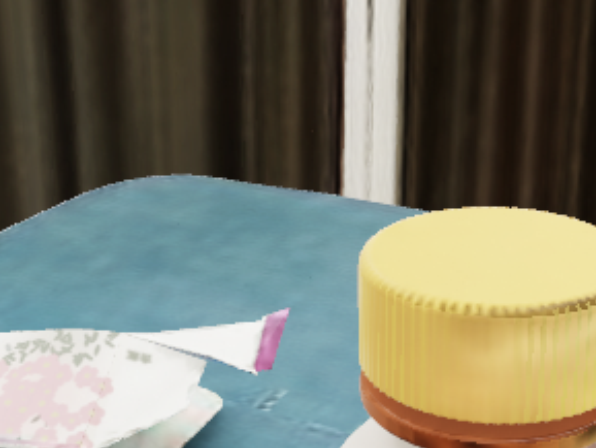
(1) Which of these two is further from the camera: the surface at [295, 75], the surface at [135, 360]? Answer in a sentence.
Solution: The surface at [295, 75] is further.
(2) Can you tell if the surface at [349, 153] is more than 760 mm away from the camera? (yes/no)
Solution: yes
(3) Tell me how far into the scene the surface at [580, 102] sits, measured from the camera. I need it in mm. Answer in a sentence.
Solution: The camera is 1076 mm from the surface at [580, 102].
